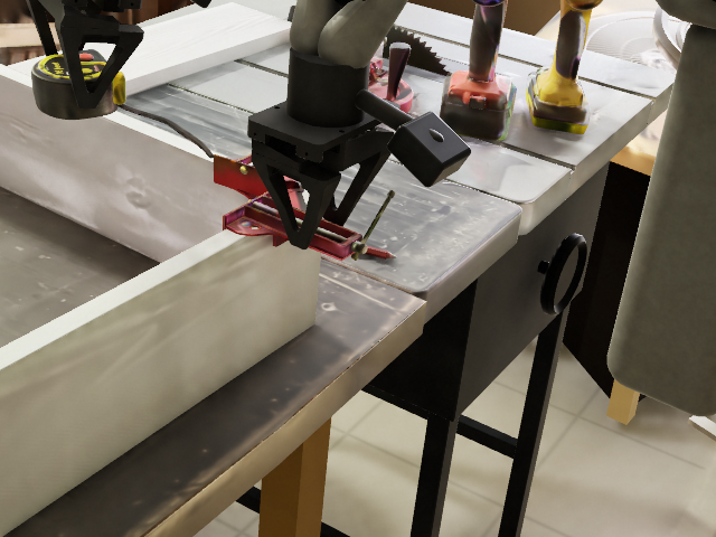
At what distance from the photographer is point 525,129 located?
1423 millimetres

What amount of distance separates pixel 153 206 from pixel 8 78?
20.3 cm

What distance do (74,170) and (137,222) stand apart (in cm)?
8.6

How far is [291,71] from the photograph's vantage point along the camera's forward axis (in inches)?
31.14

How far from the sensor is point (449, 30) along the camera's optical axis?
1722mm

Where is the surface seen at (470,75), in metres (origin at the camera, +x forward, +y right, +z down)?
(1.387, 0.135, -0.232)

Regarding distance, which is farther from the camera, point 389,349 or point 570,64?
point 570,64

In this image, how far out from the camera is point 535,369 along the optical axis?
1.871m

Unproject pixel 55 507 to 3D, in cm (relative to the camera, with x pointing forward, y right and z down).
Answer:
(77.9, -20.6, 16.2)

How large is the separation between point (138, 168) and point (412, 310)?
278 millimetres

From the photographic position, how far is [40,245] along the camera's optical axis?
1.074 meters

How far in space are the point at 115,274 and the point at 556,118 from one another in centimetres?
62.4

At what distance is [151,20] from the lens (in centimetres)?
165.1

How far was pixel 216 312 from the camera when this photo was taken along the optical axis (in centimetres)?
86.7

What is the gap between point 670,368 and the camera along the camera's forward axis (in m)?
0.824

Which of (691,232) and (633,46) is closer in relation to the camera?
(691,232)

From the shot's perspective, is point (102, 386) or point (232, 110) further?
point (232, 110)

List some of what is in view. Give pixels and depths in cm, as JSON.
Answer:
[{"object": "tape measure", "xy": [57, 92], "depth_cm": 92.7}]
